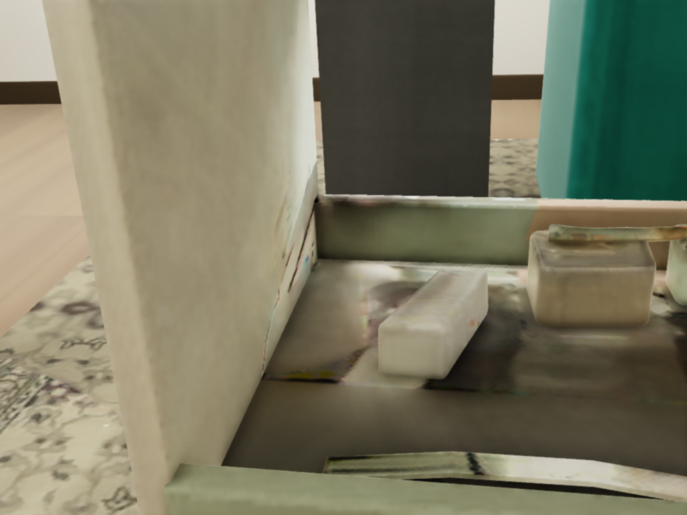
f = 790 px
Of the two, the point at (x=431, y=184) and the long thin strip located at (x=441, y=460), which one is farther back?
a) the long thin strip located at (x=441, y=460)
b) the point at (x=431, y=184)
b
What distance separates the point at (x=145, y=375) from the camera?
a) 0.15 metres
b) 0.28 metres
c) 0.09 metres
b
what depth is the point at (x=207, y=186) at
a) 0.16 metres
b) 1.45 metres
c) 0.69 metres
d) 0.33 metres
d
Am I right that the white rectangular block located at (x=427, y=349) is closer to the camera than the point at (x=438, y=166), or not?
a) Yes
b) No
a
